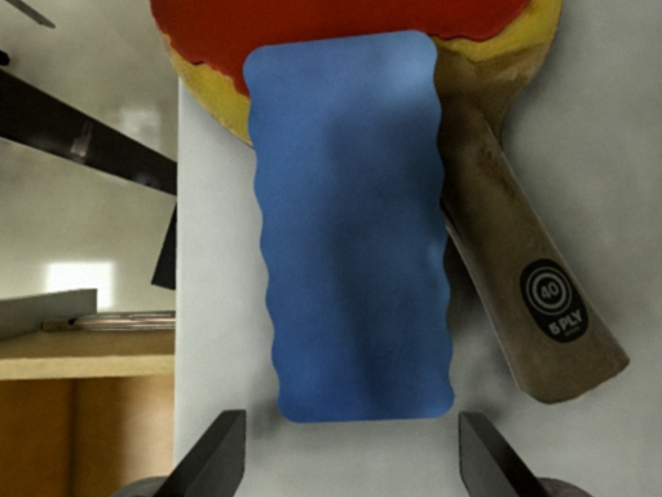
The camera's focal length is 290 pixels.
### distance from camera to point <353, 183> in m? Number only.
0.078

### How far into the scene is the blue board eraser at <320, 187>, counting from the camera in m? Number only.
0.079

### how far is it the blue board eraser at <320, 187> to point <353, 183>
(in m) Number only.
0.009

